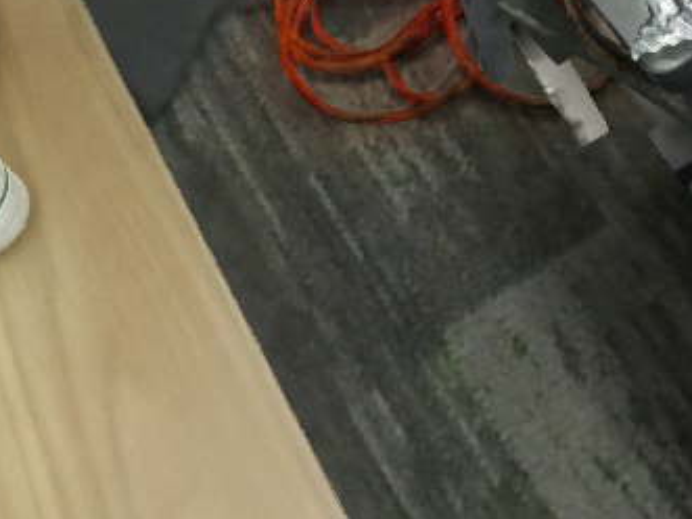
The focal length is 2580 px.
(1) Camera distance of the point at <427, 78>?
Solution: approximately 7.9 ft
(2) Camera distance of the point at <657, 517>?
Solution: approximately 6.9 ft
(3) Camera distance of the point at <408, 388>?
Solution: approximately 7.4 ft
